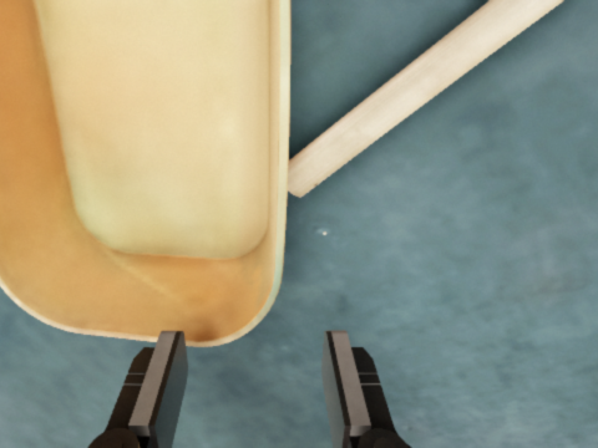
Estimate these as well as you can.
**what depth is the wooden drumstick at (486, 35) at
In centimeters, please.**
14.6 cm

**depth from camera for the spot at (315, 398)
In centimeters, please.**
25.3 cm

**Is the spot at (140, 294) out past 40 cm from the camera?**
no

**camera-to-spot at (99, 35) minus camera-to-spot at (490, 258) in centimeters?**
-4.1 cm

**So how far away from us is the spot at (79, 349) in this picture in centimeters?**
25.4 cm

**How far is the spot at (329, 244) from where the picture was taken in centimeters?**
20.5 cm

